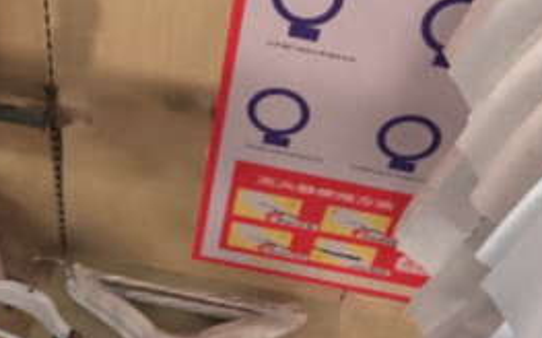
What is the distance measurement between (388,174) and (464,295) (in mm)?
287

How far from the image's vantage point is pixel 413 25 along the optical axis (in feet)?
3.195

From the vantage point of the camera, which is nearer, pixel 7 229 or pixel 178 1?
pixel 178 1

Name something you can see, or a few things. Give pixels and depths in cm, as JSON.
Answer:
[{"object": "white hanger", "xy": [7, 293], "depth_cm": 97.7}]

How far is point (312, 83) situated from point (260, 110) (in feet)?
0.326

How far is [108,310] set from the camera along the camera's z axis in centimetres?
131.0

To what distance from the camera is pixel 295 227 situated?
131.0 cm

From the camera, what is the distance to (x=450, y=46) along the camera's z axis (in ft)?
2.916

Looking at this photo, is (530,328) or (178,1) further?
(178,1)

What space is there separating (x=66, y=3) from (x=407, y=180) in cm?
61.4

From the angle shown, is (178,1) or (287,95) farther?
(287,95)

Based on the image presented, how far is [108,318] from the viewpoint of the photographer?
1305 mm

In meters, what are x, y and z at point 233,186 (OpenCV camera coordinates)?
(-0.066, 0.031, 1.247)

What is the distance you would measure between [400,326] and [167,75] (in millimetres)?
772

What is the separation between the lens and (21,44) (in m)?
1.068

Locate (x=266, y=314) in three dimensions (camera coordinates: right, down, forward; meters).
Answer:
(-0.009, 0.274, 1.341)

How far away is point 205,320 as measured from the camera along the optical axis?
138.9 centimetres

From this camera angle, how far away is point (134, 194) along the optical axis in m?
1.296
